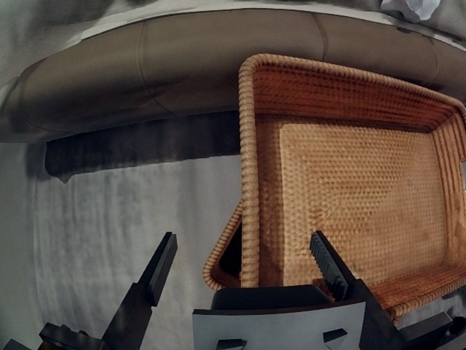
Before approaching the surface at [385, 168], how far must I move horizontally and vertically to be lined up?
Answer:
23.8 centimetres to the right, 0.1 centimetres up
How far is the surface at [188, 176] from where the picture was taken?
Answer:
47.0 centimetres
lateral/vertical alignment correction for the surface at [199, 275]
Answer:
7.0 centimetres to the left, 21.6 centimetres down
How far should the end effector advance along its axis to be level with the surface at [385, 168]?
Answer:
18.9 centimetres
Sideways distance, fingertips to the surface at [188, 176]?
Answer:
9.5 centimetres to the left
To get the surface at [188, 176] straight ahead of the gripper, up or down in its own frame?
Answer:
down
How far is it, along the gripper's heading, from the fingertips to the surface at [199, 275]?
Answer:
22.1 centimetres
